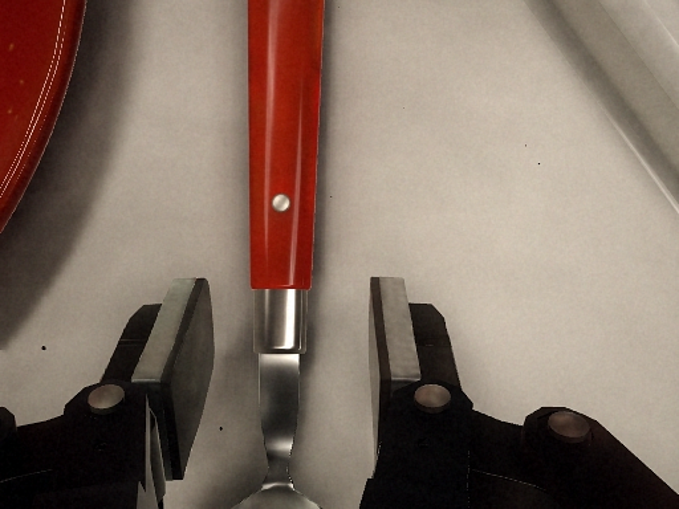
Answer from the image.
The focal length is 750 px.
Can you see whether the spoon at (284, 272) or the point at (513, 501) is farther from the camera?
The spoon at (284, 272).
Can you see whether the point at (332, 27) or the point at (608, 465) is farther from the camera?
The point at (332, 27).
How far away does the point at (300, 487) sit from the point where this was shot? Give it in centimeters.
17.7 cm.
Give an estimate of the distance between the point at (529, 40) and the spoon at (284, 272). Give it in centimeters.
8.4 cm.
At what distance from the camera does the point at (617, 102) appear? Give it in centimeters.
18.4 cm.
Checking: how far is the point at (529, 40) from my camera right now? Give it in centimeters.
18.7 cm.
